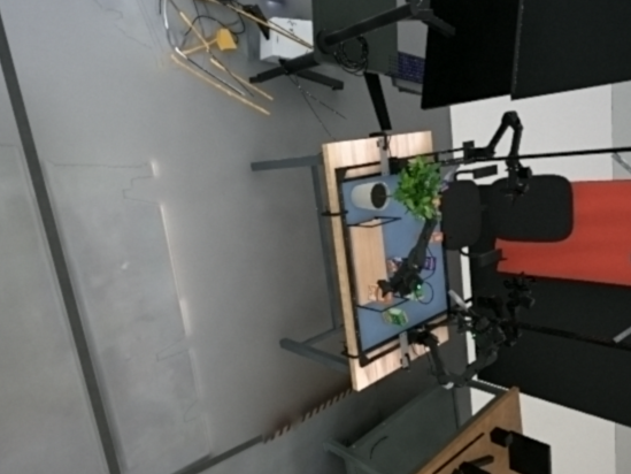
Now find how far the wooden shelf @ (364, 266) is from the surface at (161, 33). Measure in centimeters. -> 155 cm.
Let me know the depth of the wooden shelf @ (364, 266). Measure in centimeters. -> 238 cm.
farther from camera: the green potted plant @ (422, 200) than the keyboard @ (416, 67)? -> No.
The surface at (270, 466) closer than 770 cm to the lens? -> Yes.
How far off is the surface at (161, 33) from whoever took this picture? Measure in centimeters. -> 252 cm.
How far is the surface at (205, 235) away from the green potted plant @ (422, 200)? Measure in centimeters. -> 126 cm.
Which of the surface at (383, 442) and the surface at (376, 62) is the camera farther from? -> The surface at (383, 442).
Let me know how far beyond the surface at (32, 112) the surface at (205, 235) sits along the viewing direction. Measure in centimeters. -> 53 cm.
